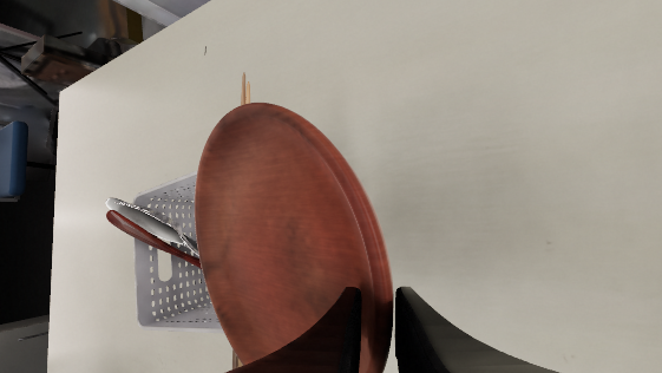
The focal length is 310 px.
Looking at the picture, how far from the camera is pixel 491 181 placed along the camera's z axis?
9.03 inches

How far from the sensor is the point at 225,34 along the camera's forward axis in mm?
447

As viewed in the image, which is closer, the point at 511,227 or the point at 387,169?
the point at 511,227

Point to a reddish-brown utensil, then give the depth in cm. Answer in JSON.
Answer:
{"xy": [145, 234], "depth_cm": 35.9}

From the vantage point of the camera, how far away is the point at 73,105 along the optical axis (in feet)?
2.500

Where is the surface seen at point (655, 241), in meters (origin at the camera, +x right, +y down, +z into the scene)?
(0.205, 0.035, 0.169)

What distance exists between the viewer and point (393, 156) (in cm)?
28.2

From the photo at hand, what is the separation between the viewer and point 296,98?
36.0cm

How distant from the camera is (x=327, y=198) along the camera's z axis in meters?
0.124

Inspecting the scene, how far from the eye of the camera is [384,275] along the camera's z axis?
0.318 ft

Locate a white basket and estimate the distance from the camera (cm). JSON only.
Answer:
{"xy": [191, 320], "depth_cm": 32.5}

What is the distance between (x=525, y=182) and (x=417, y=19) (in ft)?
0.578

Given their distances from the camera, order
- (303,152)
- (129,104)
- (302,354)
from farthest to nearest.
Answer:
(129,104)
(303,152)
(302,354)

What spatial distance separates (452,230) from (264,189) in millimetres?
165

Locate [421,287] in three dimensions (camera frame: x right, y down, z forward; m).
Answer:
(0.080, 0.088, 0.257)

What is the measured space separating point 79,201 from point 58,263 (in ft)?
0.561

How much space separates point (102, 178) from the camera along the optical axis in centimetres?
65.1

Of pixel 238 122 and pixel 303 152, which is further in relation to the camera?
pixel 238 122

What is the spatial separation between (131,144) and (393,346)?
0.562 meters
